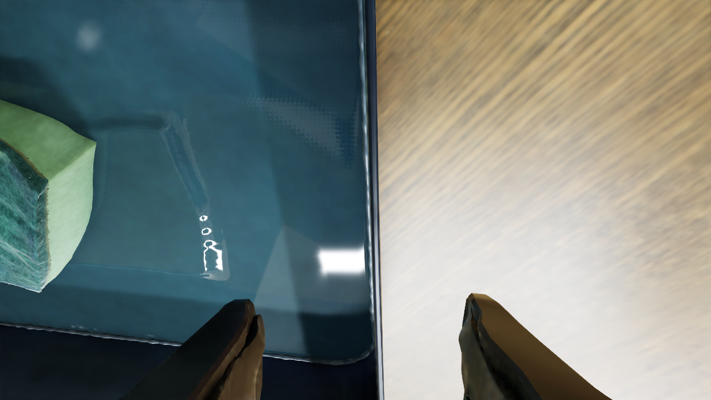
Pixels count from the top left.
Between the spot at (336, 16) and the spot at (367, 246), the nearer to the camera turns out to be the spot at (336, 16).
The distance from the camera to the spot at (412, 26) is 13.8 cm.
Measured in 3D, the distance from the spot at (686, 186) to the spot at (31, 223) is 17.0 cm.
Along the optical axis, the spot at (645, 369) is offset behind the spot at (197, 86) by 6.1 cm.
